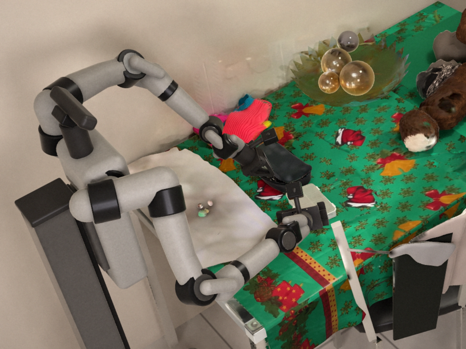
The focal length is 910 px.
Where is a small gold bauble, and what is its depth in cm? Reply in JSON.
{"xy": [333, 81], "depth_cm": 298.1}
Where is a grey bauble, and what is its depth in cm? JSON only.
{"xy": [351, 44], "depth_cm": 306.1}
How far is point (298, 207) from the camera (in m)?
2.450
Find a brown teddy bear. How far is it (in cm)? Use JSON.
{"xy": [434, 114], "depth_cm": 273.2}
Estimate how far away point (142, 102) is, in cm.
284.7
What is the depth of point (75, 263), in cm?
228.0
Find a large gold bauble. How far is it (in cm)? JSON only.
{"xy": [354, 79], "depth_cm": 292.6}
